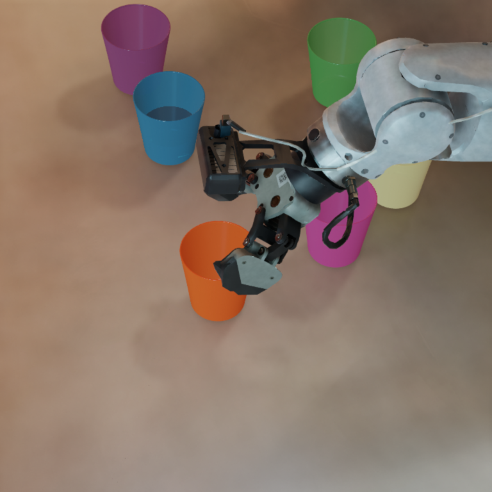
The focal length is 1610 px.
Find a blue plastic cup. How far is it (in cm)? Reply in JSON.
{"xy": [177, 106], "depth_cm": 181.9}
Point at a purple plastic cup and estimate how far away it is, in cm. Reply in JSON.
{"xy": [133, 24], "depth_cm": 187.6}
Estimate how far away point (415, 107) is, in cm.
145.0
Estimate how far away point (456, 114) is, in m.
1.54
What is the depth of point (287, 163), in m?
1.50
